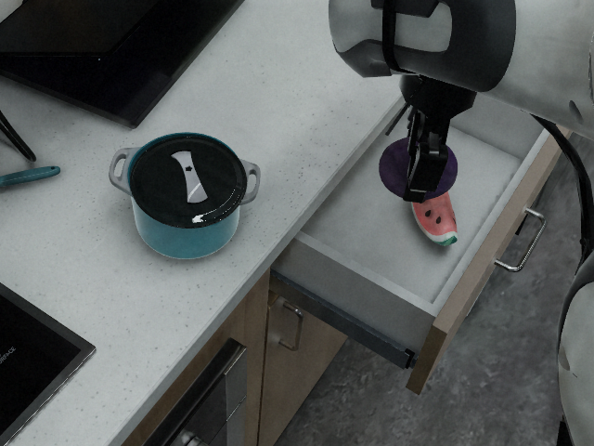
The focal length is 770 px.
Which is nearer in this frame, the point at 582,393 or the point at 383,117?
the point at 582,393

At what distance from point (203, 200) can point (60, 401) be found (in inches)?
8.82

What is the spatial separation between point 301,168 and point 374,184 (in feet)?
0.76

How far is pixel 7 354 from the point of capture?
2.318ft

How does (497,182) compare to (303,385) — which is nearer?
(497,182)

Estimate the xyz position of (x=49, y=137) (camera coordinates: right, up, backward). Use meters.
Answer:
(-0.285, 0.098, -0.882)

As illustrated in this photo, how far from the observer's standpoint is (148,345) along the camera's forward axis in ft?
2.39

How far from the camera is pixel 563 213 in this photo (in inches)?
80.29

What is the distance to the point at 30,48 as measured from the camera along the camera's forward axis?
2.897 feet

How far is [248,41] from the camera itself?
1.01 m

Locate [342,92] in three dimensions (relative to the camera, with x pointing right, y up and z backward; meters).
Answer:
(0.056, 0.164, -0.967)

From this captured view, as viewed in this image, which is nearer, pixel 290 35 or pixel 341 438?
pixel 290 35

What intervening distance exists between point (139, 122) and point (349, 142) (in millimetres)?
248

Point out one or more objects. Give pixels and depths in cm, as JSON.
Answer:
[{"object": "black power cable", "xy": [7, 133], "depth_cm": 87.1}]

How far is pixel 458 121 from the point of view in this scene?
3.805ft

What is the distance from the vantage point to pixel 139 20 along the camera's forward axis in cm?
85.3

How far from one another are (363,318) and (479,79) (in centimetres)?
57.9

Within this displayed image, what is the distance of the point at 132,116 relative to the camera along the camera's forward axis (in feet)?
2.93
